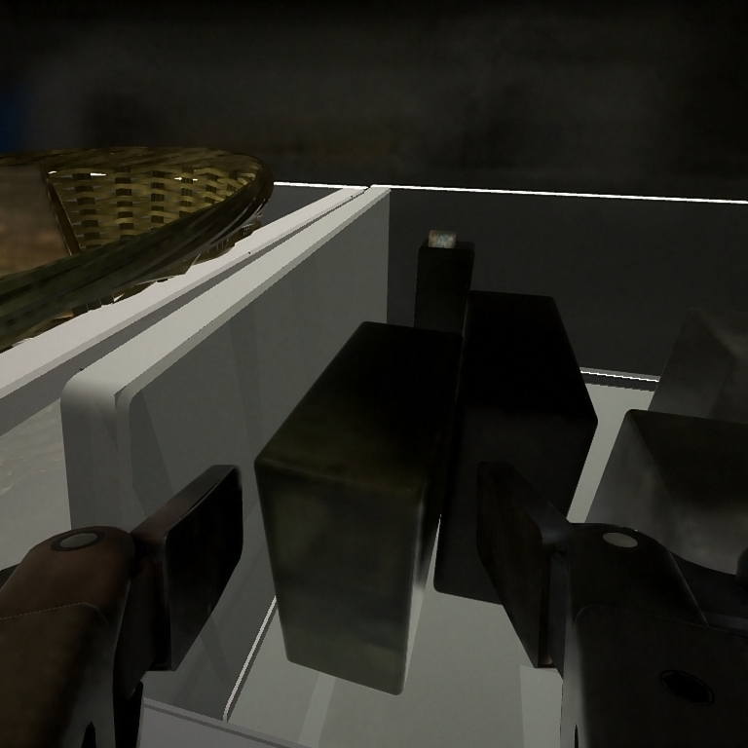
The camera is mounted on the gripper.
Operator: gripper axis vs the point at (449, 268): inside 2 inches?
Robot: No
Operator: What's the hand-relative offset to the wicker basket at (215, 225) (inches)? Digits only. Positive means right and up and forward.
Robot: -1.7, +2.8, +1.3
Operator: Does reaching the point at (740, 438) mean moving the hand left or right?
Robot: right
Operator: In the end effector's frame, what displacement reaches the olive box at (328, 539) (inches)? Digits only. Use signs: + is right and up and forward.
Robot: -0.3, -0.5, +0.3
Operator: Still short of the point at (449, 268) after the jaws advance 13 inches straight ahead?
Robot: No
